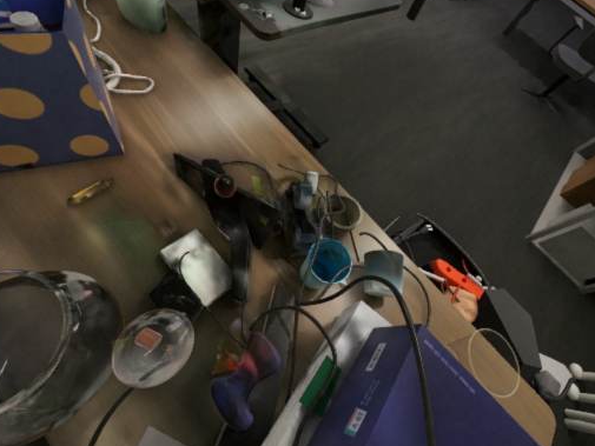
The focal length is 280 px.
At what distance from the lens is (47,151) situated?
1.627 ft

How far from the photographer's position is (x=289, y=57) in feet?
5.837

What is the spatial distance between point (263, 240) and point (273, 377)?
0.730 feet

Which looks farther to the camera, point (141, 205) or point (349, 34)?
point (349, 34)

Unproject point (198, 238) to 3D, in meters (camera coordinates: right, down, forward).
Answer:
(-0.167, 0.024, 0.502)

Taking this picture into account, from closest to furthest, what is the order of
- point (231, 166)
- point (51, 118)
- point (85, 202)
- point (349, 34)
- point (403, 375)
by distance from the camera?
1. point (403, 375)
2. point (51, 118)
3. point (85, 202)
4. point (231, 166)
5. point (349, 34)

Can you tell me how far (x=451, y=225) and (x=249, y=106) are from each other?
1299 millimetres

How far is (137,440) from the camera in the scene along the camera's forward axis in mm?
398

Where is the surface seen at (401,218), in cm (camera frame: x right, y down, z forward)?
(55.6, -3.0, 141.9)

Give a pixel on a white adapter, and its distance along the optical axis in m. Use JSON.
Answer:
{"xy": [204, 265], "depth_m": 0.485}

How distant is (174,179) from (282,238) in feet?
0.785

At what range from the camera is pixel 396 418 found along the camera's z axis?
0.238 m

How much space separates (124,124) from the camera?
0.593 meters

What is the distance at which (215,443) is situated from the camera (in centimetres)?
41.2

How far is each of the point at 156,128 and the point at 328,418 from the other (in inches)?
23.76

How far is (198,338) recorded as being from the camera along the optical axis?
0.460m

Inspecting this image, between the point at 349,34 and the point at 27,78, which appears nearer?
the point at 27,78

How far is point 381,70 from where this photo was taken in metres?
1.983
